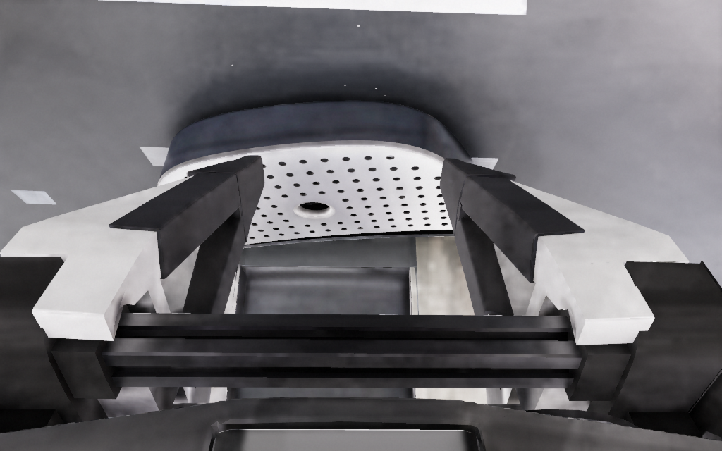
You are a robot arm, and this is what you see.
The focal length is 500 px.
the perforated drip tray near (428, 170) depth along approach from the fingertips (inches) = 2
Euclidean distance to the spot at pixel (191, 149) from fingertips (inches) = 4
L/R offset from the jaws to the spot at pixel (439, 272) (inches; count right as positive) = 2
